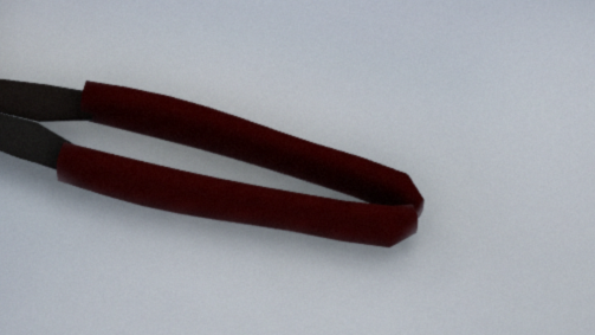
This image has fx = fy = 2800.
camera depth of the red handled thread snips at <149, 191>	55 cm
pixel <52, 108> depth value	56 cm
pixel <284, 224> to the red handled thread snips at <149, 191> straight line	3 cm
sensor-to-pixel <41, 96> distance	56 cm
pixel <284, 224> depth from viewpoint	55 cm
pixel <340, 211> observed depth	54 cm
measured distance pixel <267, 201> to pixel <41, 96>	5 cm
